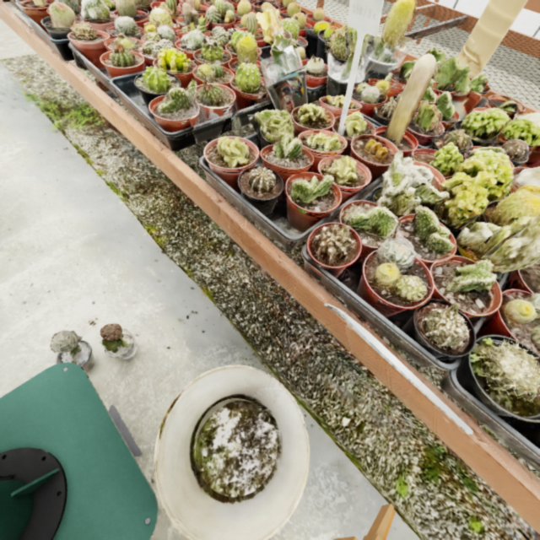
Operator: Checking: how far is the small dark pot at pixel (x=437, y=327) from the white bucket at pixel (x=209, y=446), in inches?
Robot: 32.9
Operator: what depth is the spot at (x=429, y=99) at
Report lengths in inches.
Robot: 28.4
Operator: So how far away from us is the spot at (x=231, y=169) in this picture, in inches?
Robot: 18.7
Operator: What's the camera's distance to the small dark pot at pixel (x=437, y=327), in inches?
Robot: 13.3
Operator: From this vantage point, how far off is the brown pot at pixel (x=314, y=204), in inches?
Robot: 18.3
